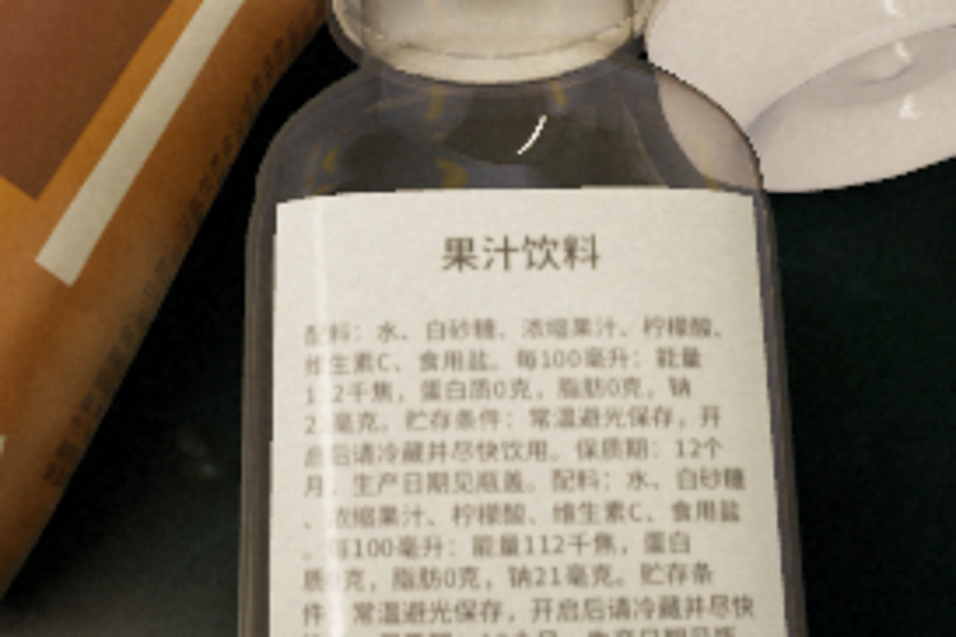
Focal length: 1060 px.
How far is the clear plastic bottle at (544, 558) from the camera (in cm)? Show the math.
True size ≈ 5.1 cm
Edge pixels: (238, 558), (801, 558)
Size in pixels = 801 − 238 = 563 px
Depth = focal length × true size ÷ size in pixels = 1060 × 5.1 ÷ 563 = 9.6 cm
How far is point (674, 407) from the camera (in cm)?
9.4
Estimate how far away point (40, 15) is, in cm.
11.1
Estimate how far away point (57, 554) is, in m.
0.148
